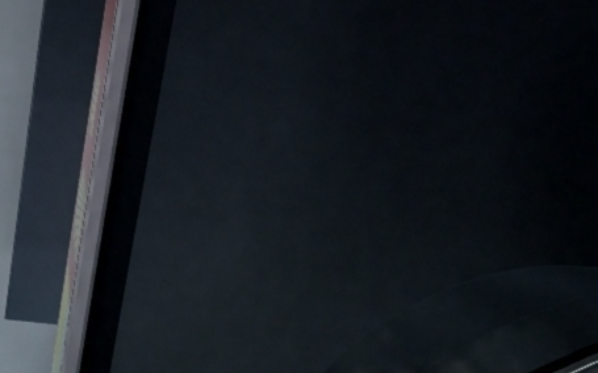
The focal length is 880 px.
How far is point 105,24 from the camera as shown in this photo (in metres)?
0.280

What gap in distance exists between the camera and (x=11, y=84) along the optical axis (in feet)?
3.836

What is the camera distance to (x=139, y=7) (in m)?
0.254

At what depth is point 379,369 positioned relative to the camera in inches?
5.87

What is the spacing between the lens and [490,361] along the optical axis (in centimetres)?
12.7

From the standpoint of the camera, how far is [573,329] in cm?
12.8

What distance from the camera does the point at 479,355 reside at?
0.428ft

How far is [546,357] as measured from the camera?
123mm

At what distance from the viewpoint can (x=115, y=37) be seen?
0.254m
